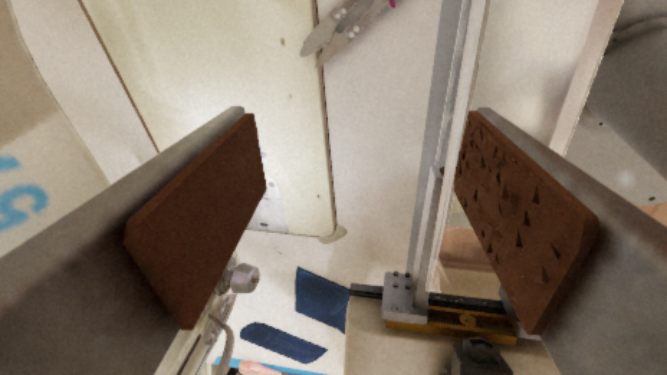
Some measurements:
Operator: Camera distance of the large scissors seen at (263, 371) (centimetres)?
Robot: The camera is 66.6 centimetres from the large scissors seen at (263, 371).
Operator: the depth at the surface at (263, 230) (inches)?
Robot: It's 14.2 inches away.
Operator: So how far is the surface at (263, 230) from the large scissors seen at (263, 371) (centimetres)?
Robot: Around 46.5 centimetres, point to point.
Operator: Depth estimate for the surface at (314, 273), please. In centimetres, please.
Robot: I'd estimate 39.8 centimetres.
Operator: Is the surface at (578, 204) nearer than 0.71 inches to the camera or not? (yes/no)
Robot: no
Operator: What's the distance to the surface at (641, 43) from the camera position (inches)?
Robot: Estimated at 15.3 inches.
